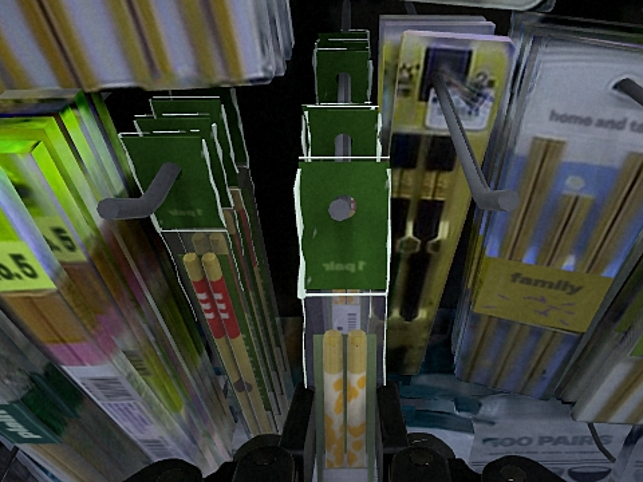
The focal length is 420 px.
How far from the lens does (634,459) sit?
45.5 cm

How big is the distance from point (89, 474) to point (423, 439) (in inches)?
9.54

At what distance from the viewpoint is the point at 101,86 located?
0.149 meters

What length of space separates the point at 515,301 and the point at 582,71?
15.3cm

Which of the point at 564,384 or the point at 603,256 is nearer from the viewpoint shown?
the point at 603,256

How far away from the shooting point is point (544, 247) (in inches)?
9.49

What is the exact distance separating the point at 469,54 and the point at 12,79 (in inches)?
6.72

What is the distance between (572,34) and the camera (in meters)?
0.189

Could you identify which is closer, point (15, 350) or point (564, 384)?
point (15, 350)

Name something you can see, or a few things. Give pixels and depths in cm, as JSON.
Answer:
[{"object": "green chopstick pack", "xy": [344, 371], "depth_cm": 12.2}, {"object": "metal display hooks", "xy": [635, 93], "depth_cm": 16.6}, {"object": "chopstick packs", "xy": [12, 280], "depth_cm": 13.9}, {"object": "red white chopstick pack", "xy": [253, 399], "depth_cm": 23.2}]

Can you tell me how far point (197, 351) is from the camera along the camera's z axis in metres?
0.255

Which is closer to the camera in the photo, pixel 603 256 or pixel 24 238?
pixel 24 238

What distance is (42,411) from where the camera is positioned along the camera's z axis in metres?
0.210

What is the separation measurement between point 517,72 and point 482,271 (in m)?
0.124

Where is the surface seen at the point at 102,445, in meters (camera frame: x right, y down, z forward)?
(-0.130, 0.122, 0.263)

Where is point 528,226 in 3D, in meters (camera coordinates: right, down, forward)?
(0.121, -0.008, 0.237)

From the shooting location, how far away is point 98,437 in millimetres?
256

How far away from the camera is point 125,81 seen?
14.8cm
